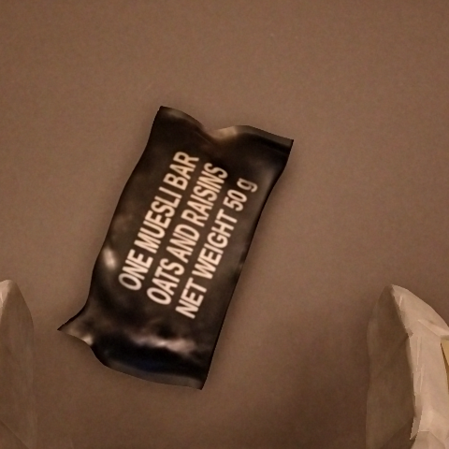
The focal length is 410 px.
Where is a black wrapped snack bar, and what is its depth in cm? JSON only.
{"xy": [169, 303], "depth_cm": 16.5}
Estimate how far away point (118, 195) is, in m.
0.19
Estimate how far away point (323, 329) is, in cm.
17.5
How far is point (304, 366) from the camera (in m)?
0.17
